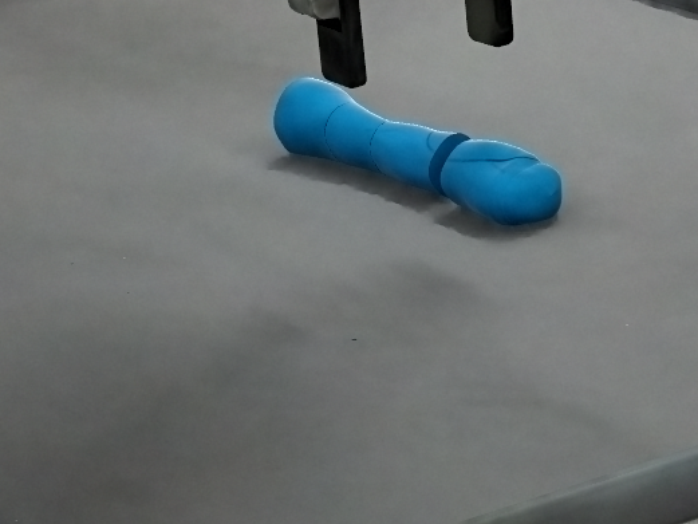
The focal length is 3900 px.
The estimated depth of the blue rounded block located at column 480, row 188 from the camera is 1.5 m.
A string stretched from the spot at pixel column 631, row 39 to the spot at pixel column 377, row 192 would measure 0.2 m.
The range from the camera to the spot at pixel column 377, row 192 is 1.5 m.
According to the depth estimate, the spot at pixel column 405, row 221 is 1.5 m from the camera.
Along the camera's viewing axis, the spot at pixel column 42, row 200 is 1.6 m out.
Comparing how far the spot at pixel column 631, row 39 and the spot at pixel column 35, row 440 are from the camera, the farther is the spot at pixel column 631, row 39.
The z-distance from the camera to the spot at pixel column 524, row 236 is 1.5 m.
